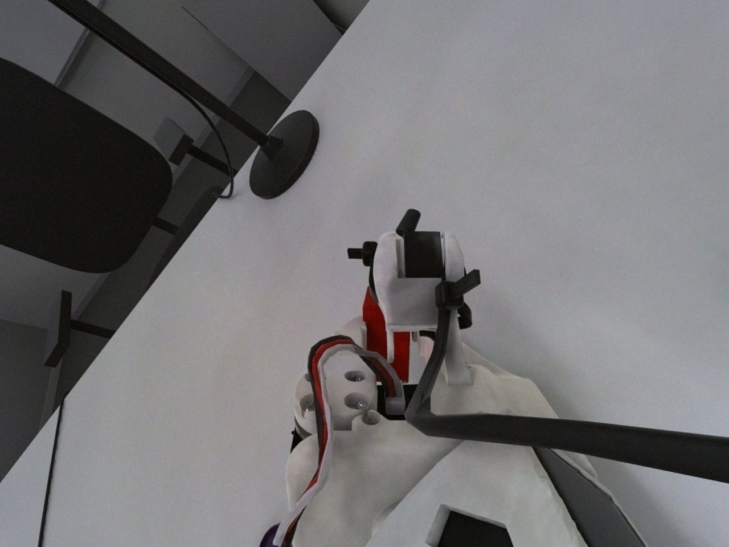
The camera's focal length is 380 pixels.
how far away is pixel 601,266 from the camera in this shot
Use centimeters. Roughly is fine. Approximately 18 cm.
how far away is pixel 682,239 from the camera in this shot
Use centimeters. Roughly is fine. Approximately 16 cm.
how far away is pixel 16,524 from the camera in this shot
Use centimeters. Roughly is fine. Approximately 57 cm.
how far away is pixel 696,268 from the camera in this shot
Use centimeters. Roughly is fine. Approximately 16 cm.
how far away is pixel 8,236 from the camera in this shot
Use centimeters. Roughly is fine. Approximately 105 cm.
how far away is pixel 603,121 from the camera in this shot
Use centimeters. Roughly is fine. Approximately 21 cm.
